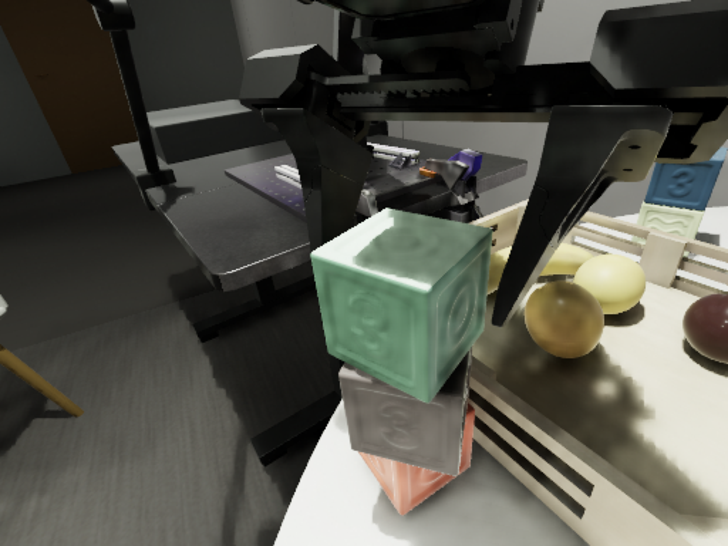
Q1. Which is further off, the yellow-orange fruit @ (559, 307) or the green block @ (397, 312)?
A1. the yellow-orange fruit

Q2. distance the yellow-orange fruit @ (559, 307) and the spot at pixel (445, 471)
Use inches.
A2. 6.2 inches

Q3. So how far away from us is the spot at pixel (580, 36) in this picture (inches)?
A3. 41.8 inches

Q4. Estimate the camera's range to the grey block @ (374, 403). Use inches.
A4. 6.7 inches

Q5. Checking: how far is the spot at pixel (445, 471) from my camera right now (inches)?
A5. 6.9 inches

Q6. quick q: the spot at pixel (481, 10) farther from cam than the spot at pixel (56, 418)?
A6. no

